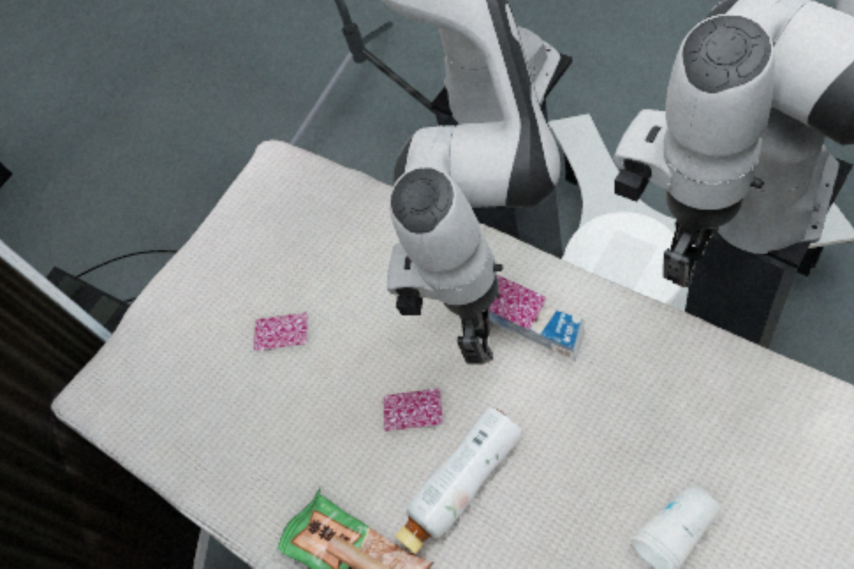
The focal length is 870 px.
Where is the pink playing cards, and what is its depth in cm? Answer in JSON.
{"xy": [414, 409], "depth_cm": 126.6}
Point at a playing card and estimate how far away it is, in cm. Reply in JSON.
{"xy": [279, 332], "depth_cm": 136.7}
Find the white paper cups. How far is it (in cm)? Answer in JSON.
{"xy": [682, 529], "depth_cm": 107.2}
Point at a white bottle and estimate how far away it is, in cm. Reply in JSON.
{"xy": [430, 513], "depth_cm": 113.6}
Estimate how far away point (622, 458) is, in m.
1.187
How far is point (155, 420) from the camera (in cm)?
132.7
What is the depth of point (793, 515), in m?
1.115
